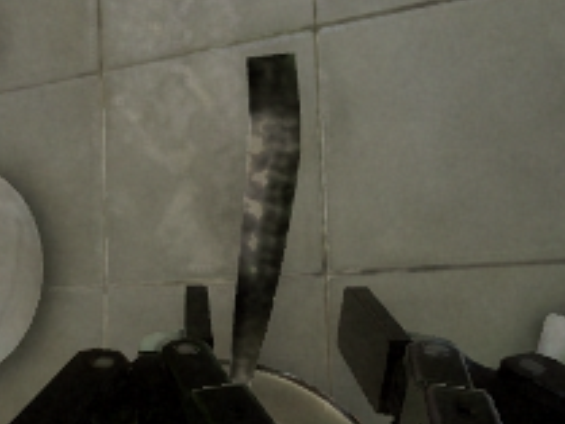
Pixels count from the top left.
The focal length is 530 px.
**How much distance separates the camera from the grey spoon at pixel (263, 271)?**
16.8 cm

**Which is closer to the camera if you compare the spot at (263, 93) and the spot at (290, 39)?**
The spot at (263, 93)

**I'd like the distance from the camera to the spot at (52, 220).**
26.2 cm

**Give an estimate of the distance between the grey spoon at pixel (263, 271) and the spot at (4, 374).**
17.7 cm

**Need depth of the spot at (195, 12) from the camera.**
27.3 cm

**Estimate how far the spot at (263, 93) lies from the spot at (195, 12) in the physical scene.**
13.7 cm

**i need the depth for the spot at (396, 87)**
25.4 cm

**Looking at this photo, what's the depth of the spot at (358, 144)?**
25.1 cm

